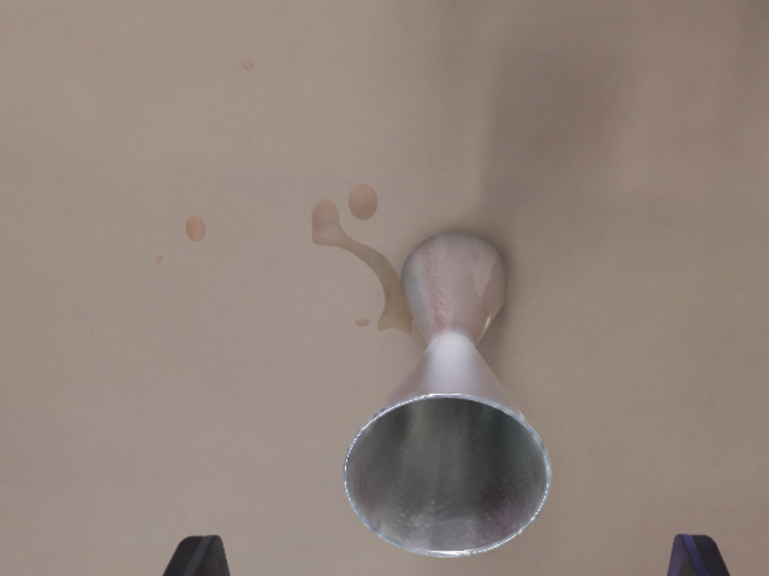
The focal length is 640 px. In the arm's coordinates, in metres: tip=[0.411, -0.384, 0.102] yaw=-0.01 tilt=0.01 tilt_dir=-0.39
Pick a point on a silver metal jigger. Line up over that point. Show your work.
Silver metal jigger: at (451, 459)
Where the gripper would land: (455, 351)
Gap right in the image ≈ -0.001 m
Gap up in the image ≈ -0.015 m
Image right, in the arm's axes = (cos(yaw), sin(yaw)) = (cos(-0.01), sin(-0.01)) = (1.000, -0.010)
Image up, in the arm's axes = (-sin(yaw), cos(yaw)) = (0.010, 1.000)
Move = gap right × image right + gap up × image up = -0.001 × (1.000, -0.010) + (-0.015) × (0.010, 1.000) = (-0.001, -0.015) m
Target = tip + move = (0.411, -0.384) + (-0.001, -0.015) = (0.410, -0.399) m
Distance to move = √((-0.001)² + (-0.015)²) = 0.015 m
Lined up before moving (within 0.02 m)? 0.015 < 0.02, so yes
